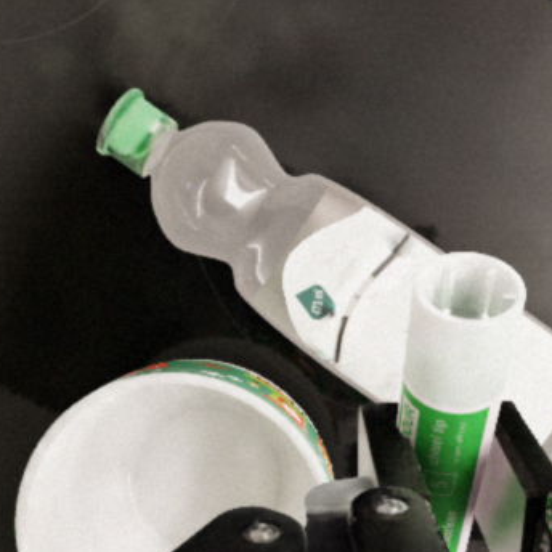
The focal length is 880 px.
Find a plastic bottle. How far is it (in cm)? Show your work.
Position in the image: (349, 284)
Opposite edges: (253, 308), (339, 184)
Apparent size = √((339 − 253)² + (308 − 184)²) = 151 px
Actual size ≈ 5.9 cm
Distance = focal length × actual size ÷ apparent size = 880 × 5.9 ÷ 151 = 34.4 cm
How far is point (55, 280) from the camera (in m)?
0.408
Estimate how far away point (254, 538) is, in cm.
12.0
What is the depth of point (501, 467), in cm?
14.9
